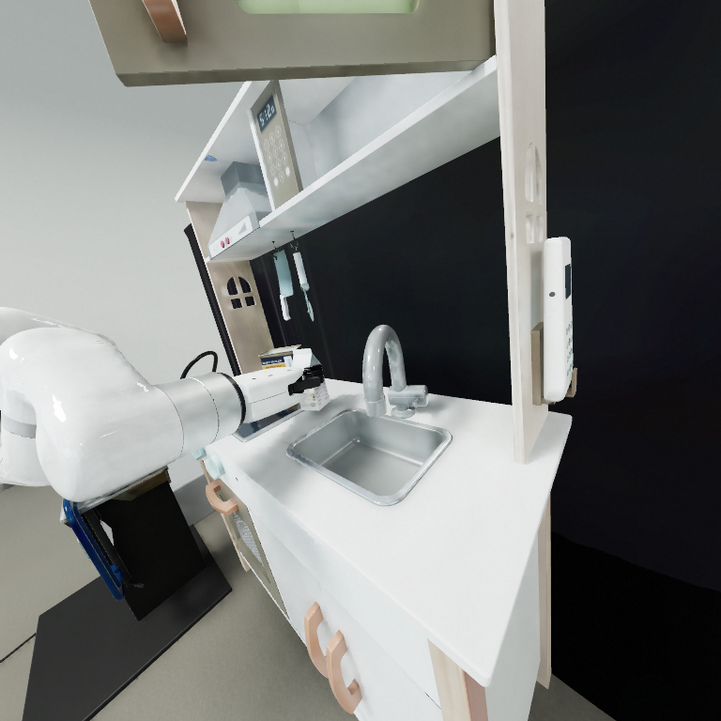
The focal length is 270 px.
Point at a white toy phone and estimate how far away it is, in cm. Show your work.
Position in the image: (557, 248)
Endpoints: (558, 237), (558, 401)
Apparent size = 401 − 237 = 164 px
Real size ≈ 14.3 cm
Depth = focal length × real size ÷ apparent size = 270 × 14.3 ÷ 164 = 23.5 cm
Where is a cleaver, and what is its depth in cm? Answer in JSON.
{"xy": [282, 268], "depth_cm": 55.0}
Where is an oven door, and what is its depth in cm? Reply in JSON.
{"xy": [256, 560], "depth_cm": 61.1}
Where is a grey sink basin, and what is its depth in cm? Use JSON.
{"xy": [341, 454], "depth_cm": 42.1}
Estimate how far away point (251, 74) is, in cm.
15.8
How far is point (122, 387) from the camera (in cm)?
21.7
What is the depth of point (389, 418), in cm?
39.3
